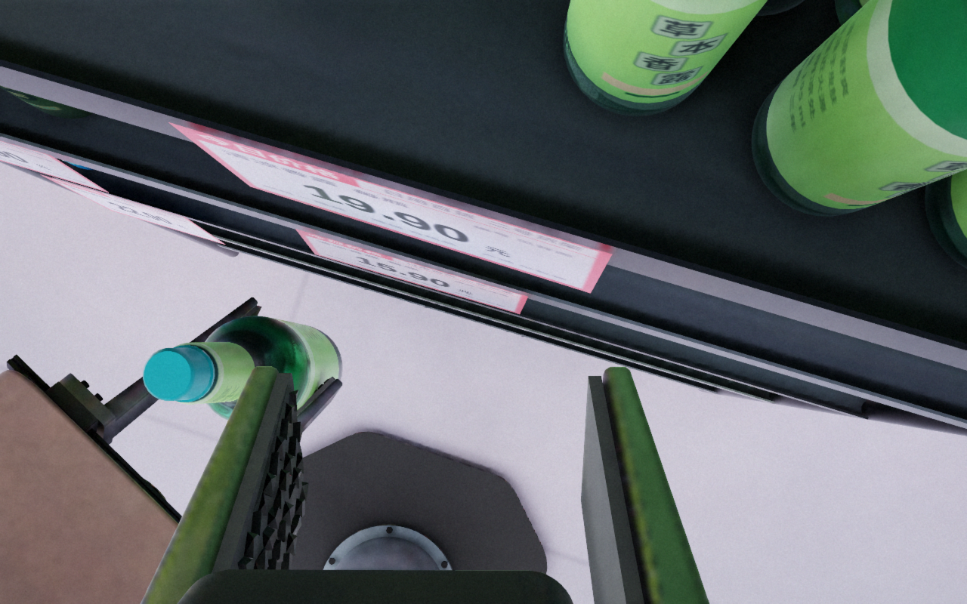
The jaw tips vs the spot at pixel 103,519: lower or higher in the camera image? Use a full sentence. In the camera image, the jaw tips appear higher than the spot at pixel 103,519.
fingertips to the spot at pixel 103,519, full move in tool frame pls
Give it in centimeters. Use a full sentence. The displacement from the fingertips to the spot at pixel 103,519 in the end-effector frame is 14.4 centimetres to the left, 17.3 centimetres down and 18.1 centimetres forward.
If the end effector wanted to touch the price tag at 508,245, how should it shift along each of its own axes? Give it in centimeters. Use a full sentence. It's 1.5 centimetres to the right, 5.5 centimetres down and 18.6 centimetres forward in the gripper's frame.
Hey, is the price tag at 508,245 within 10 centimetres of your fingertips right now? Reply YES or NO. NO
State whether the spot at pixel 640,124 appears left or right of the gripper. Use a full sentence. Horizontally, the spot at pixel 640,124 is offset from the gripper to the right.
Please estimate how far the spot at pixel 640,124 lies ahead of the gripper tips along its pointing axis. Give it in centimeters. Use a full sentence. For the fingertips to be even with the spot at pixel 640,124, the arm must advance 18.9 centimetres.
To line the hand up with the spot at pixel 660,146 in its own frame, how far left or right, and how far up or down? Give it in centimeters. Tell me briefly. Move 6.4 centimetres to the right and 1.8 centimetres down.
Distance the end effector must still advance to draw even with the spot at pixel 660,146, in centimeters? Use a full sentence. Depth-wise, along the approach, the spot at pixel 660,146 lies in front of the fingers by 18.5 centimetres.
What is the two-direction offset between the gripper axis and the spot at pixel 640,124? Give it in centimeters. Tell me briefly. It's 5.8 centimetres to the right and 1.2 centimetres down.
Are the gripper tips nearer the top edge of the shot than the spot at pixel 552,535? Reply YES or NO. YES.
